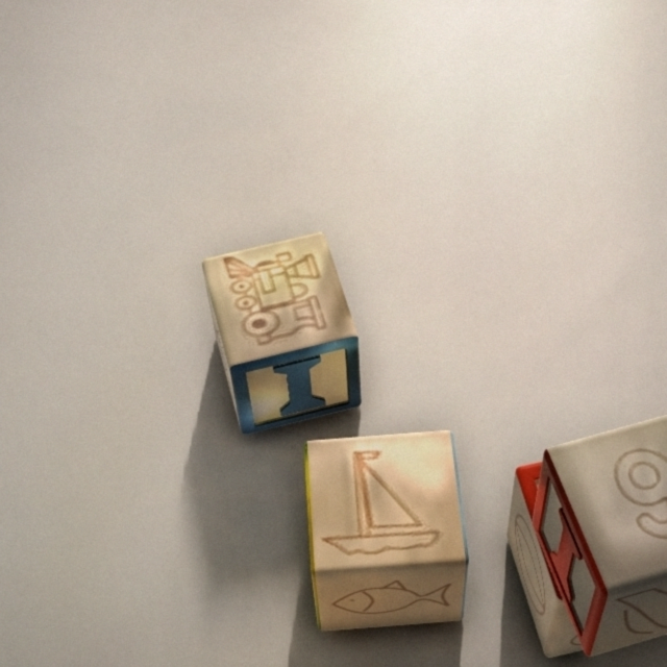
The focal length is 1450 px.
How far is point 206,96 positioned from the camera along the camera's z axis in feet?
1.280

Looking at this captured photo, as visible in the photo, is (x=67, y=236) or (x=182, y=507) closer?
(x=182, y=507)

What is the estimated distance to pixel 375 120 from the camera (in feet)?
1.257

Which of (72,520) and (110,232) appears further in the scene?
(110,232)

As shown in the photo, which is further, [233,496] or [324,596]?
[233,496]

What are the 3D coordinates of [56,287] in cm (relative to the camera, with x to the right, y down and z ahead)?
(-6.8, -1.1, 35.7)

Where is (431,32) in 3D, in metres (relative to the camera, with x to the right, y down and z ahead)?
(0.027, -0.083, 0.400)

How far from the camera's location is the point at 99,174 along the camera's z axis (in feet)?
1.235

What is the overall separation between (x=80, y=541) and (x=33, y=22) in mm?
163

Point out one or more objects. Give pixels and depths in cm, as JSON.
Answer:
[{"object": "train picture letter block", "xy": [278, 365], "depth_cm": 31.1}, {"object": "sailboat picture block", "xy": [416, 566], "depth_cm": 28.0}]

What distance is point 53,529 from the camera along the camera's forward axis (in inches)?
12.62

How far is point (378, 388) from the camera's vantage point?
337 mm

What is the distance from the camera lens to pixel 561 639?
0.954ft

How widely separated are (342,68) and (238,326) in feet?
0.362

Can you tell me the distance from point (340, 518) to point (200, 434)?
5.8cm

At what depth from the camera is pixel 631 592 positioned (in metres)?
0.244

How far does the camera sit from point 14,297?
0.356 meters

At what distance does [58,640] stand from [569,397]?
126 mm
